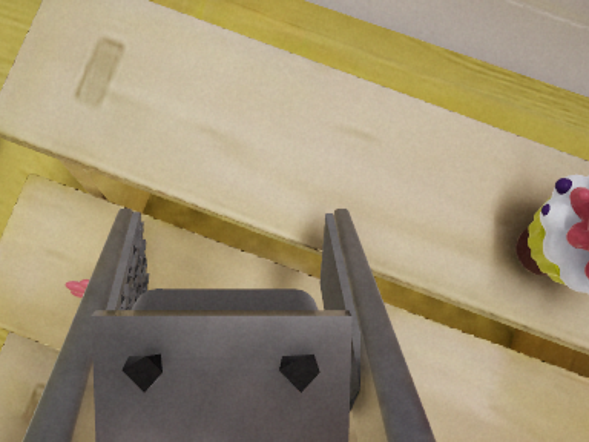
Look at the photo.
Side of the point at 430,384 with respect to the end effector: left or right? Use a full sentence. The point at 430,384 lies to the gripper's right.
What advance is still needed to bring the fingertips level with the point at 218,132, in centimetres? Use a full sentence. Moving straight along its axis, the tool tip reaches the level of the point at 218,132 after 4.5 centimetres.
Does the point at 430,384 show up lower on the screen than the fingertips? Yes.
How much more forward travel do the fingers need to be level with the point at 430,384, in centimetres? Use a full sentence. In the gripper's forward direction, the gap from the tips to the point at 430,384 measures 3.6 centimetres.
